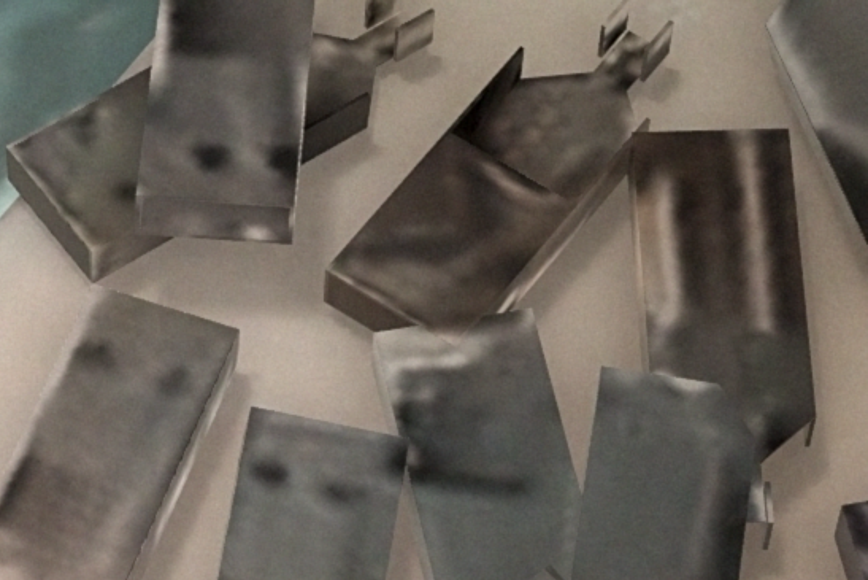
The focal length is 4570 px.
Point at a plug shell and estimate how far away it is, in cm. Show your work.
Location: (732, 282)
Edge pixels: (639, 346), (807, 330)
Apparent size = sqrt((807 - 639)**2 + (346 - 330)**2) = 169 px
True size ~ 1.2 cm
Distance from the camera = focal length * true size / apparent size = 4570 * 1.2 / 169 = 32.4 cm
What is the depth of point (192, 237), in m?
0.35
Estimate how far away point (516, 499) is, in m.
0.34
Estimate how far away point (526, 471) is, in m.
0.34
